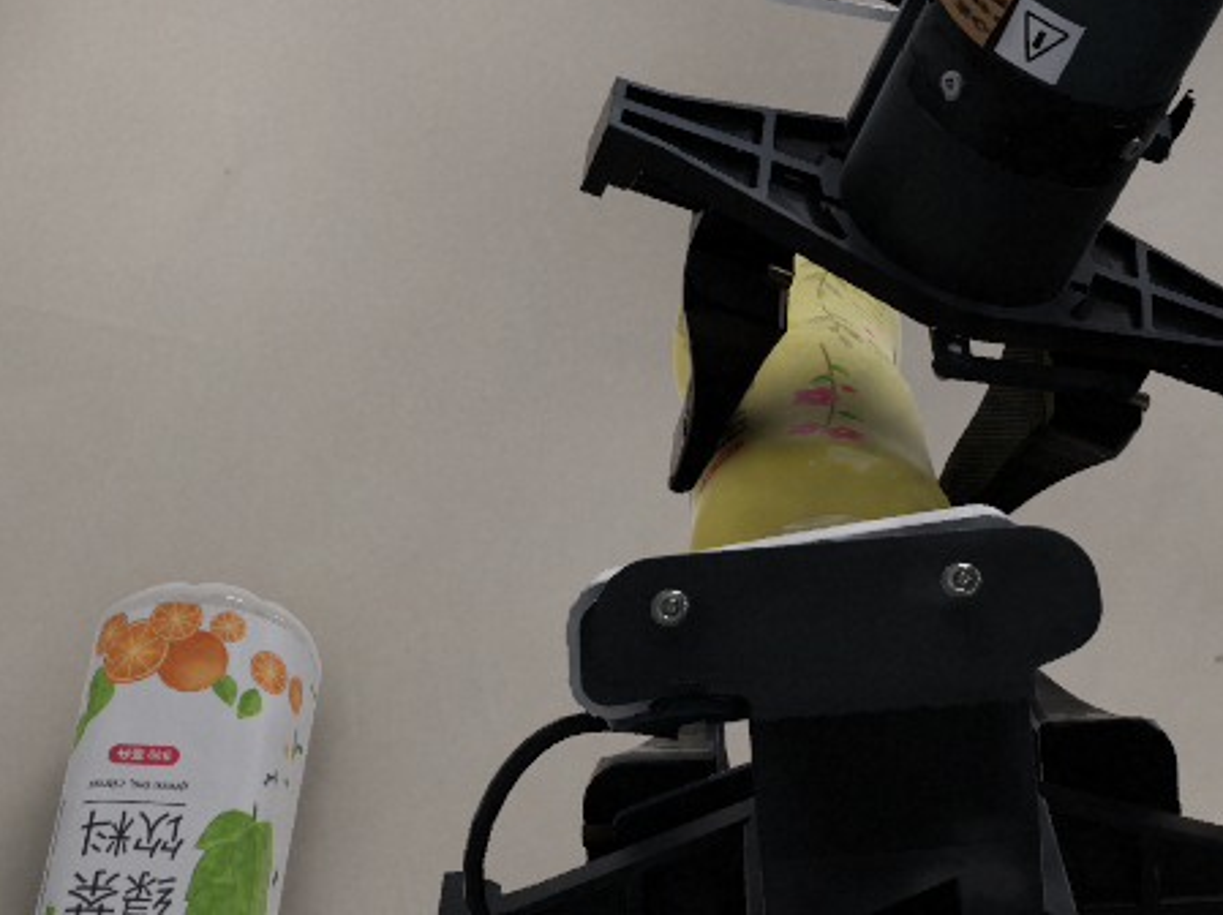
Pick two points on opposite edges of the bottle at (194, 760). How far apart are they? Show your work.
Actual size: about 6.8 cm
Endpoints: (74, 738), (301, 780)
Size in pixels = sqrt((301 - 74)^2 + (780 - 738)^2) = 231 px
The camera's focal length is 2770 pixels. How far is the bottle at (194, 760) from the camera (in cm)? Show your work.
Distance from the camera = focal length * actual size / size in pixels = 2770 * 6.8 / 231 = 81.5 cm
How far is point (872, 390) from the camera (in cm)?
66.1
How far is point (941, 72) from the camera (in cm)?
57.5
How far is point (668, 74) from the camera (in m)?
1.02
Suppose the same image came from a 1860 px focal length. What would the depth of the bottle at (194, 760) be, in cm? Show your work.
Distance from the camera = focal length * actual size / size in pixels = 1860 * 6.8 / 231 = 54.8 cm
